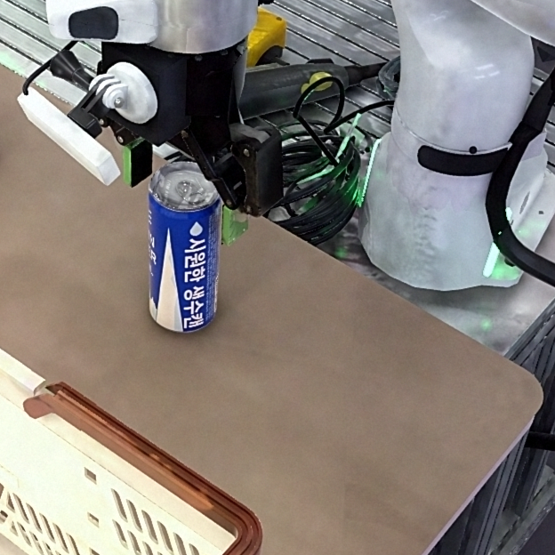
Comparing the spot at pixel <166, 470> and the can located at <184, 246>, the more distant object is the can located at <184, 246>.
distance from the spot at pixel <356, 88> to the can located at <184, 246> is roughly 54.6 cm
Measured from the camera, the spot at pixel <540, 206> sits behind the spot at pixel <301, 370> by 27.3 cm.
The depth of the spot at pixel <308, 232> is 121.6 cm.
